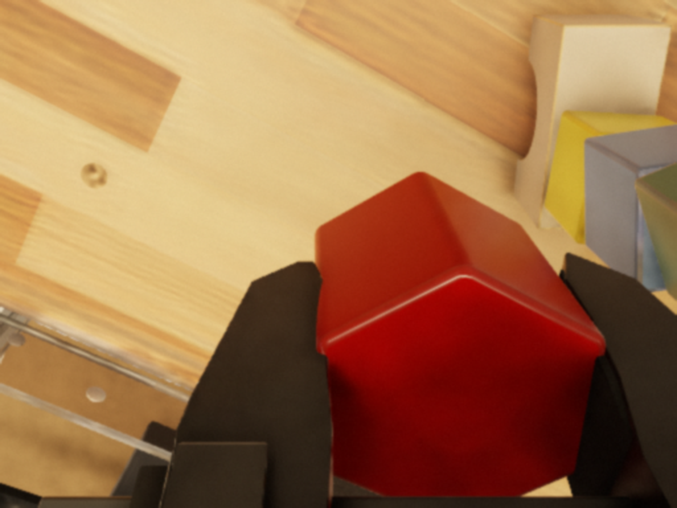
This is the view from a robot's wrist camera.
Question: What's the camera depth reading for the red block at 427,361?
Answer: about 8.9 cm

Question: Order pixel 0,28 and pixel 567,35 by distance to the camera: which is closest?
Answer: pixel 567,35

Question: How much distance separates the camera from the natural wood block at 590,56?
Answer: about 18.7 cm

Question: Say the depth of pixel 19,233.
Answer: about 24.0 cm

Question: Which has more distance from the camera: pixel 199,207 or pixel 637,24?
Answer: pixel 199,207

Question: How far from the camera would you say pixel 503,388 is?
Answer: about 9.1 cm

